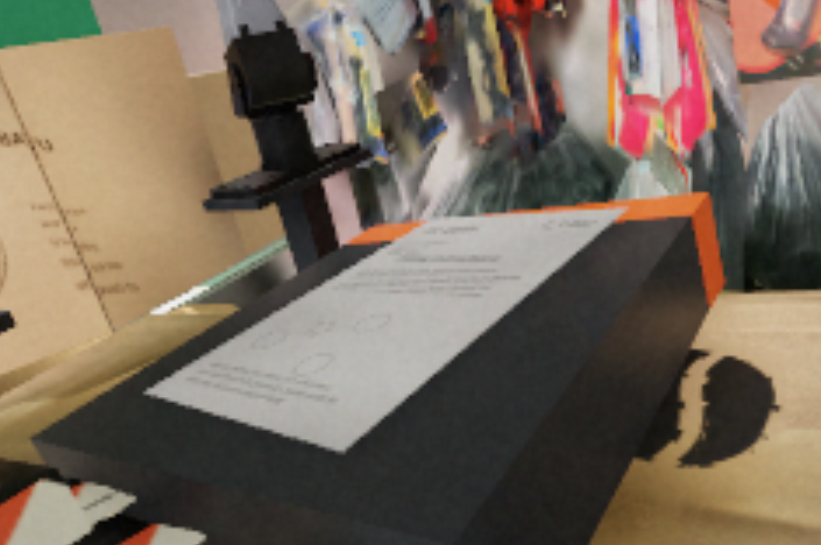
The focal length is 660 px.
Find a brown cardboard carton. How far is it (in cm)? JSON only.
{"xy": [106, 106], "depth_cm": 118.3}
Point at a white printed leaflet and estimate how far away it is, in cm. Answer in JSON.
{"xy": [393, 309], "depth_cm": 23.0}
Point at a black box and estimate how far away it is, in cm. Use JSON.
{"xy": [508, 462], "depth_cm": 13.6}
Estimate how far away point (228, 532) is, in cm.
16.9
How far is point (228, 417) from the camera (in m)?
0.189
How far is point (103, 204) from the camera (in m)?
1.183
